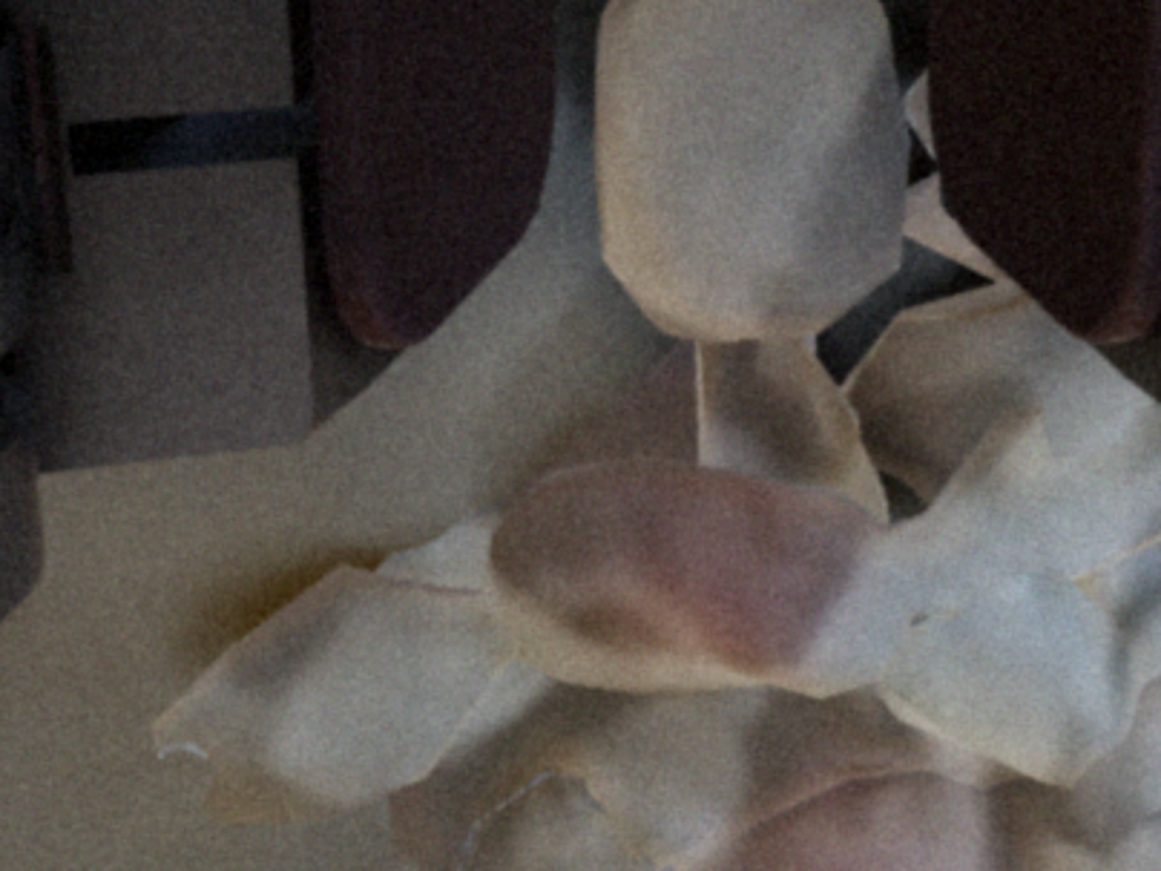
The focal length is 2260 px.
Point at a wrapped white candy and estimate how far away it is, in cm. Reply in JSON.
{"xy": [808, 219], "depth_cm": 15.0}
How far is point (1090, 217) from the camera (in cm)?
11.9
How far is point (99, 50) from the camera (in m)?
0.105
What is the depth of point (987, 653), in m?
0.159
